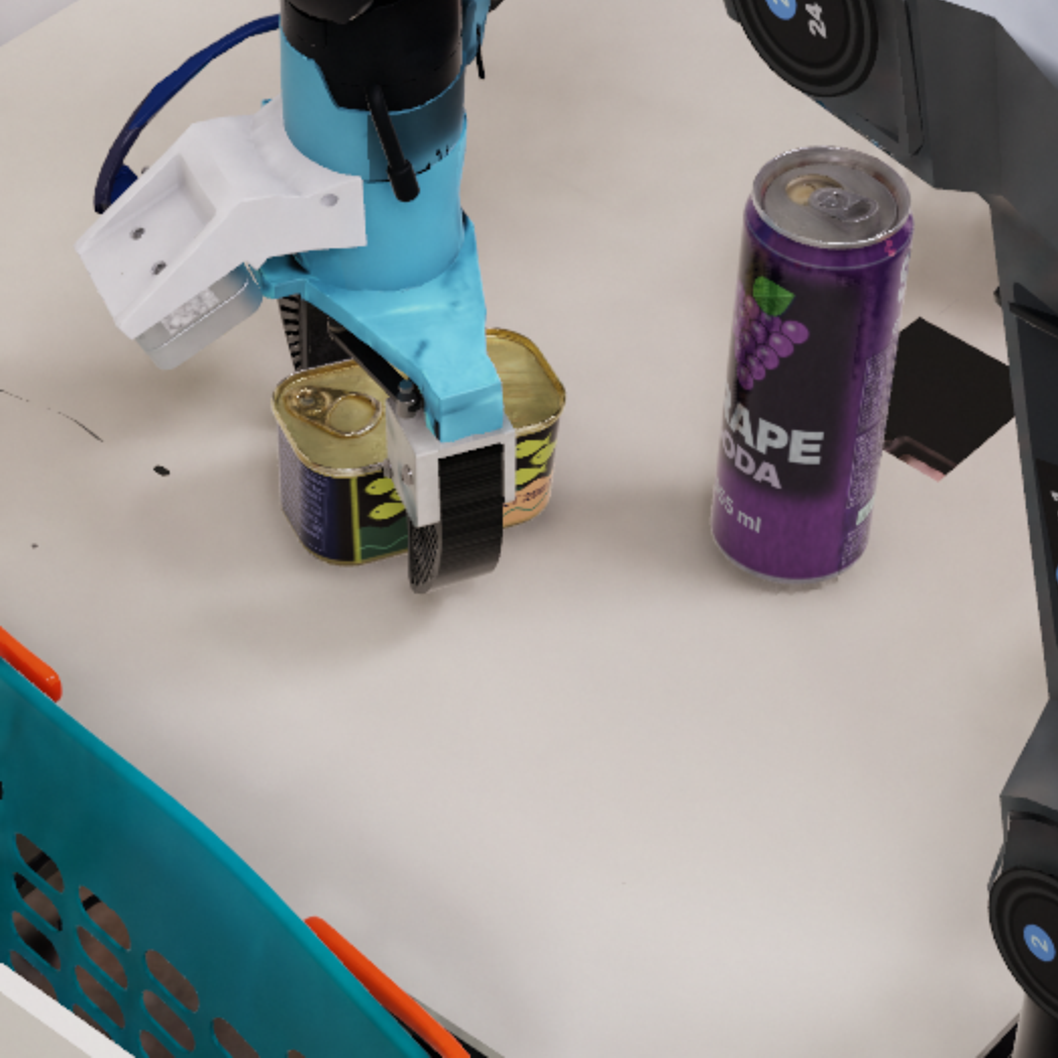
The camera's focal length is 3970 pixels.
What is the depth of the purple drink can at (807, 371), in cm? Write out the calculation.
Real span ≈ 15.9 cm
Edge pixels: (777, 583), (839, 147)
Apparent span = √((839 − 777)² + (583 − 147)²) = 440 px
Distance from the camera = focal length × real span ÷ apparent span = 3970 × 15.9 ÷ 440 = 143.5 cm
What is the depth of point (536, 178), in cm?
156.1
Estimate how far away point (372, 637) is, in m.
1.361
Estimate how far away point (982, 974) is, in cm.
126.4
